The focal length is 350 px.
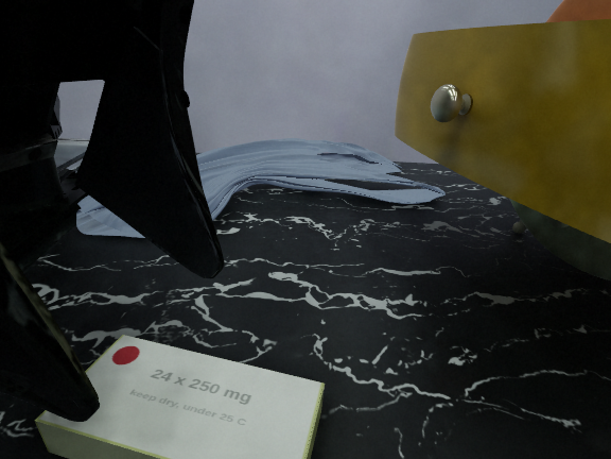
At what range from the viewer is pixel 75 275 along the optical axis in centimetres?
25.5

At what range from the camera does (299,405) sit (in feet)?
0.48

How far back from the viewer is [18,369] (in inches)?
3.64

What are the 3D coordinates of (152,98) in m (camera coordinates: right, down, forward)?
(-0.057, -0.049, 0.131)

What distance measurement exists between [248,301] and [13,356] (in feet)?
0.51

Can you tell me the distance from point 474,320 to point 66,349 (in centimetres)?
23.1

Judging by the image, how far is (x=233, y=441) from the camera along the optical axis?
0.437 feet

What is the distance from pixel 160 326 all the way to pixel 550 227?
317 millimetres

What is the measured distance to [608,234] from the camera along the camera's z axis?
0.462 ft

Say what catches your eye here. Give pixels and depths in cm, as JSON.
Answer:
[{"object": "pale blue strip", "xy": [220, 170], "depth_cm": 39.8}]

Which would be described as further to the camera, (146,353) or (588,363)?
(588,363)

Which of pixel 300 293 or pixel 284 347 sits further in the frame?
pixel 300 293

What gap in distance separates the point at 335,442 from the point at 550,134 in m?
0.17

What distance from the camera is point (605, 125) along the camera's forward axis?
13.6 centimetres

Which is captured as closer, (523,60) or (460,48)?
(523,60)

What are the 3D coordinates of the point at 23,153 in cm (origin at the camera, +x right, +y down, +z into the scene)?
(-11.0, -3.0, 14.0)

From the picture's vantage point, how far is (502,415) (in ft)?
0.56

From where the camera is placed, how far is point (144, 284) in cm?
25.0
